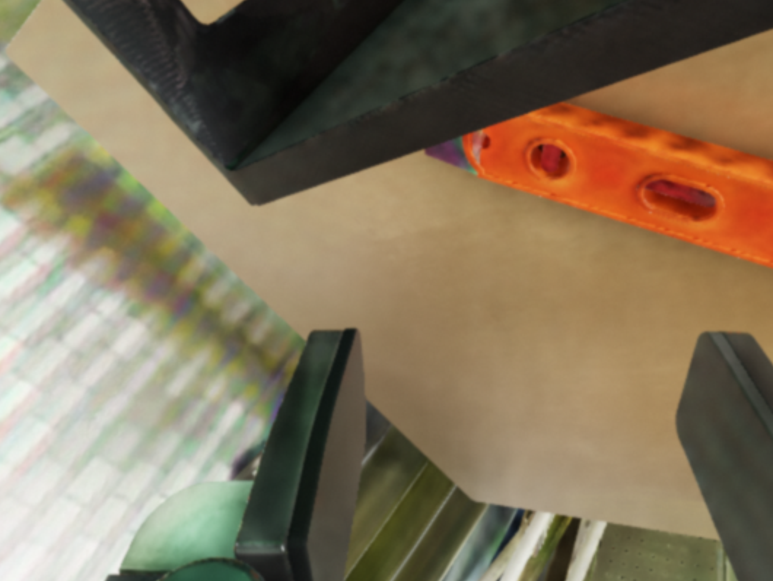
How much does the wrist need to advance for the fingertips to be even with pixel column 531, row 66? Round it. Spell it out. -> two centimetres
